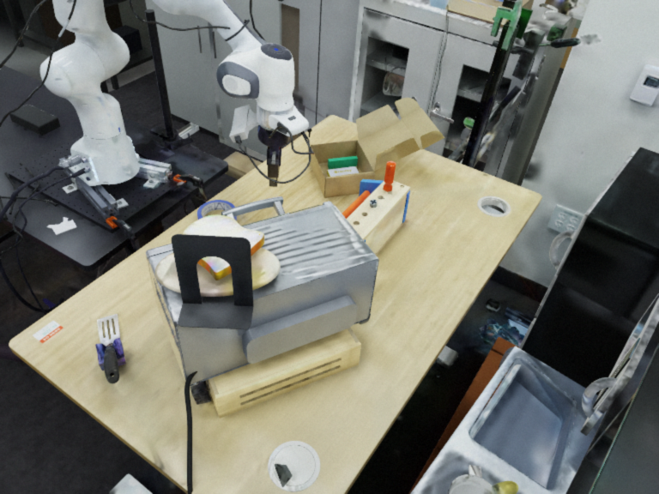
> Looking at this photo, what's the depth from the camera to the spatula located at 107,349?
3.6 feet
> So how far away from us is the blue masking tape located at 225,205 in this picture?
4.9 feet
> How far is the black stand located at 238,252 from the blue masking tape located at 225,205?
2.2 feet
